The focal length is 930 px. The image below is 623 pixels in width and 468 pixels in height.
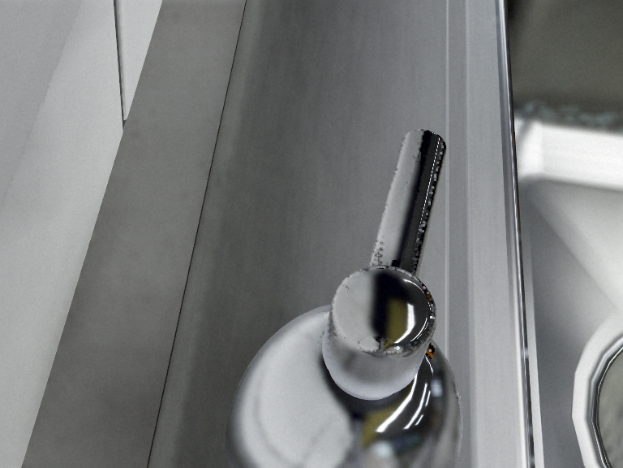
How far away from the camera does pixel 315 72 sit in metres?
0.319

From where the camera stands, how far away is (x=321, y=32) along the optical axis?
1.089ft

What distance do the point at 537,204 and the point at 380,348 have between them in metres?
0.307

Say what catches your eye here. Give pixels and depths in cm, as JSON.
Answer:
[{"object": "faucet handle", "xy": [370, 326], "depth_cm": 18.2}]

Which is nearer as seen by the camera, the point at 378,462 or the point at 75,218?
the point at 378,462

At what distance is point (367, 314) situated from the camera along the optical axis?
18.3cm

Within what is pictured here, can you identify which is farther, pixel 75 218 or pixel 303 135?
pixel 303 135

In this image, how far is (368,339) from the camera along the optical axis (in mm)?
181

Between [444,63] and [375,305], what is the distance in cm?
16.8

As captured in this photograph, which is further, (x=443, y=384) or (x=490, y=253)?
(x=490, y=253)

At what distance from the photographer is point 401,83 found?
32.1 centimetres

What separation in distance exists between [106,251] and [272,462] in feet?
0.305

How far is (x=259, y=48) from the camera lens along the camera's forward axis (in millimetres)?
324

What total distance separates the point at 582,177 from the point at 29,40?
1.177 feet

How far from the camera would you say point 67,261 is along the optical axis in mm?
243

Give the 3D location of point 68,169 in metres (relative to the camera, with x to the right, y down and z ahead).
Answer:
(-0.060, -0.016, 0.229)

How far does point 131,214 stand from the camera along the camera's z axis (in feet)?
0.916

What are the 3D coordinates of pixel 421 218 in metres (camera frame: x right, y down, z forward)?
(0.025, -0.003, 0.208)
